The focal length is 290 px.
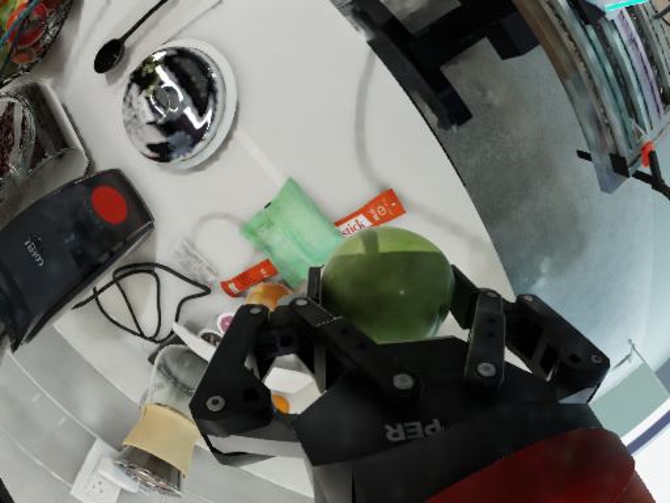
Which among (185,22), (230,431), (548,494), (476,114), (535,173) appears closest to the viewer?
(548,494)

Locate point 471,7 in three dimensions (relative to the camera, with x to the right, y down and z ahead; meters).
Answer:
(0.382, -0.683, 0.546)

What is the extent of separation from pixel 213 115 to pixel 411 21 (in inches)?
41.46

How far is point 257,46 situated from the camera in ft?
0.802

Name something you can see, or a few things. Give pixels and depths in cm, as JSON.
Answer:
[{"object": "silver lid", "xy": [189, 94], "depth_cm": 23.5}, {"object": "green snack packet", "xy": [296, 219], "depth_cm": 31.5}, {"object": "red packet", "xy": [370, 212], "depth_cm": 31.5}, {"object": "black coffee grinder", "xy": [59, 263], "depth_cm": 18.3}, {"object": "black measuring spoon", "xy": [104, 58], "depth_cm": 22.3}]

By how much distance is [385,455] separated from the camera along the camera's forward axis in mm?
41

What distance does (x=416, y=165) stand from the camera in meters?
0.299

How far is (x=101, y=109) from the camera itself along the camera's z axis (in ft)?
0.874

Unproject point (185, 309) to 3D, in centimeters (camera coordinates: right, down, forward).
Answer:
(-23.2, 9.0, 40.4)

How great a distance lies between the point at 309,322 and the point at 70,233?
0.268m

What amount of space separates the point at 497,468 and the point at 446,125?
1.224 meters

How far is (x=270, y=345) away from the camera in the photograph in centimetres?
11.1

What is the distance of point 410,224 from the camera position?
33.0cm

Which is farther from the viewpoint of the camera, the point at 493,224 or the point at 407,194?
the point at 493,224

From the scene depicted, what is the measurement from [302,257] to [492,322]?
0.257 m

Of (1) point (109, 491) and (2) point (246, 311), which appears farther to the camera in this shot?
(1) point (109, 491)

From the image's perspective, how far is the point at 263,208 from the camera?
32.6 centimetres

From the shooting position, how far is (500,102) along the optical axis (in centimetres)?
97.2
